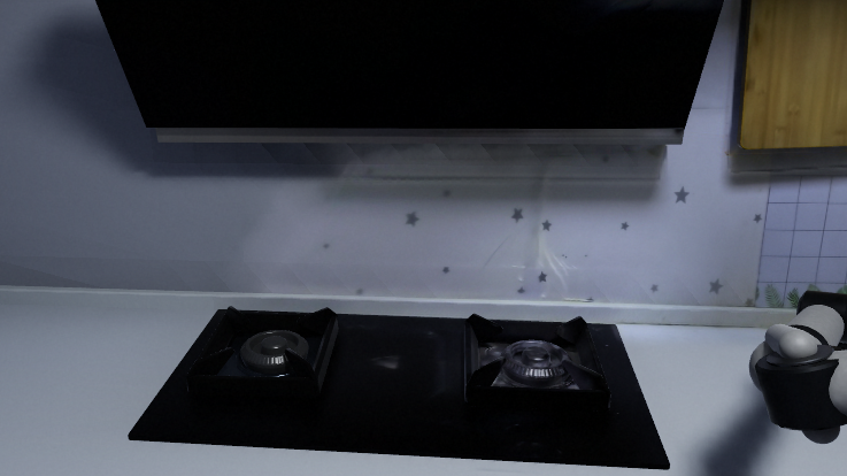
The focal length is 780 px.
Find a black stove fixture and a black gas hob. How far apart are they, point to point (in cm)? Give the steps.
Black stove fixture: pixel (477, 327), depth: about 137.0 cm
Black gas hob: pixel (371, 399), depth: about 121.7 cm
Offset across the image: about 20.6 cm
Depth offset = 137.0 - 121.7 = 15.3 cm
Distance = sqrt(offset across the image^2 + depth offset^2) = sqrt(20.6^2 + 15.3^2) = 25.7 cm
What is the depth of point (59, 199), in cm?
154.2
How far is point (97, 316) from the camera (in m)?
1.542
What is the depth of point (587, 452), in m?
1.076
